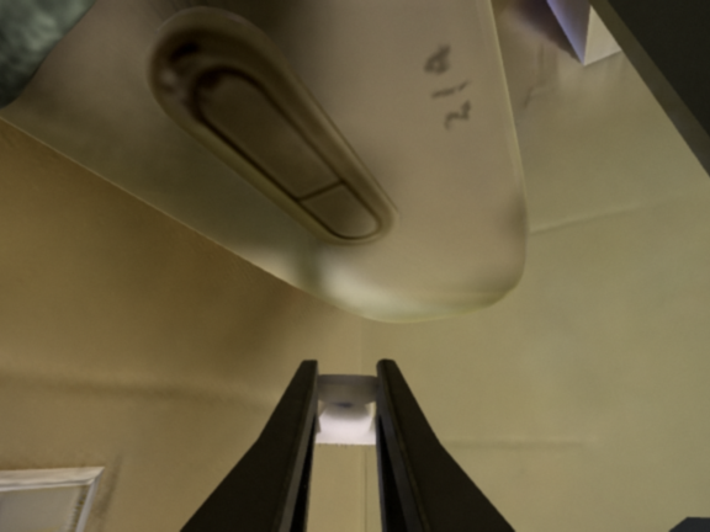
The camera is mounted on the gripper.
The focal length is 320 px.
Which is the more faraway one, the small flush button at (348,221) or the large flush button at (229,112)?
The small flush button
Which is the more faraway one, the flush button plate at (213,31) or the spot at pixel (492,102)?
The spot at pixel (492,102)
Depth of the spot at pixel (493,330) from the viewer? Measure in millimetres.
470 mm
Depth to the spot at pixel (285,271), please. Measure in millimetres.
205 mm
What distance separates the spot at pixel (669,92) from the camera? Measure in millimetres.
202 mm
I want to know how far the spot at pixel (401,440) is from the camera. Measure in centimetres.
6.6 cm
